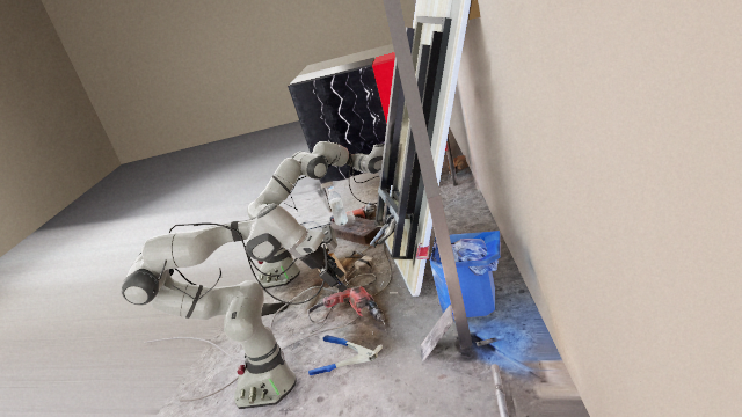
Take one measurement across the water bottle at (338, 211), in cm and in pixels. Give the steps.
Physical span ≈ 19.7 cm
Edge pixels: (332, 191), (342, 224)
Apparent span = sqrt((342 - 332)^2 + (224 - 191)^2) = 34 px
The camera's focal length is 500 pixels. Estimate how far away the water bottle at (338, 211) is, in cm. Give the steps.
Depth = focal length * physical span / apparent span = 500 * 19.7 / 34 = 289.7 cm
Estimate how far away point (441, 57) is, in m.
1.846
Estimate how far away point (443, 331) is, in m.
1.729
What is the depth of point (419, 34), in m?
2.136
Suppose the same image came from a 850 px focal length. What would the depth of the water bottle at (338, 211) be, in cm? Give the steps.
Depth = focal length * physical span / apparent span = 850 * 19.7 / 34 = 492.5 cm
